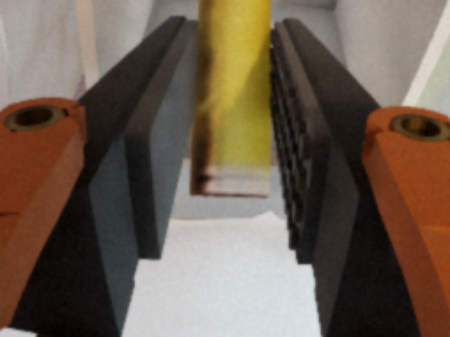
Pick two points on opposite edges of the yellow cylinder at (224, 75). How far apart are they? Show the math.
True size ≈ 1.7 cm
Opposite edges: (197, 74), (269, 77)
Apparent size = sqrt((269 - 197)^2 + (77 - 74)^2) = 72 px
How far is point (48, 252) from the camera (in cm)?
3.9
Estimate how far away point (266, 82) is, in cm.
10.2
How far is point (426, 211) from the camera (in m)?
0.026
